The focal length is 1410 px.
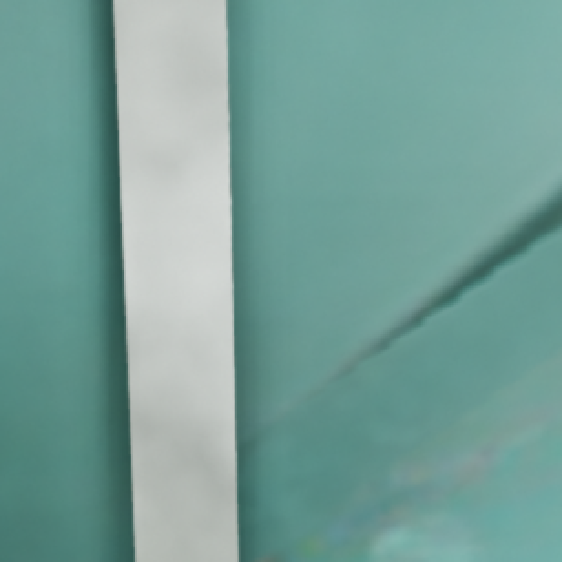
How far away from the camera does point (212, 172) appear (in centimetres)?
12.2

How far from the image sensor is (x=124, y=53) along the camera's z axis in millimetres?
120

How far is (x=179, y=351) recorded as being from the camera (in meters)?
0.125

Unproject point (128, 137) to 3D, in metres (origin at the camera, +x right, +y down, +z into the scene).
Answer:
(-0.013, -0.012, 0.121)

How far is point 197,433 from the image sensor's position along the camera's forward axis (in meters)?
0.126

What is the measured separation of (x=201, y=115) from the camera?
122 millimetres

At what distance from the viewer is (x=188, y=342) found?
0.125 metres

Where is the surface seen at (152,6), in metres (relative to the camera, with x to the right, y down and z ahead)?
(-0.011, -0.023, 0.120)

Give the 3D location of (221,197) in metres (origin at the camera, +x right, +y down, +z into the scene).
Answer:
(-0.005, -0.007, 0.123)

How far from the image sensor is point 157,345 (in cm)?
12.4

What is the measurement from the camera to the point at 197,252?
0.405 feet

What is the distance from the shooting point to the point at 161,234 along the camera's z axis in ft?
0.403
